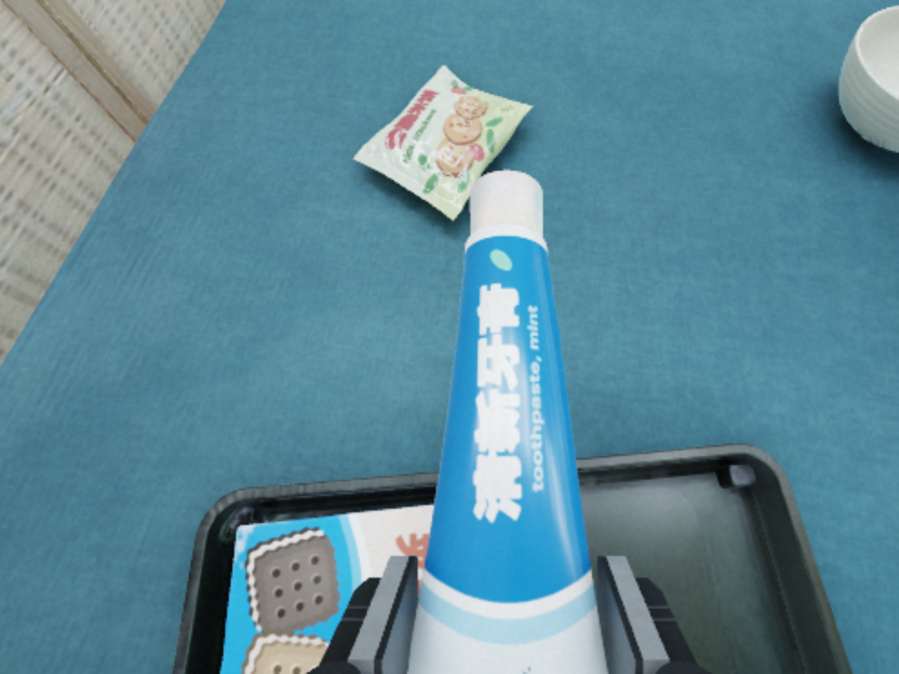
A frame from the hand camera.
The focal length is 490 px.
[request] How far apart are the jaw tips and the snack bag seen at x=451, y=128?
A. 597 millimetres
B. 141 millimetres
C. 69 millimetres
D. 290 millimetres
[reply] D. 290 millimetres
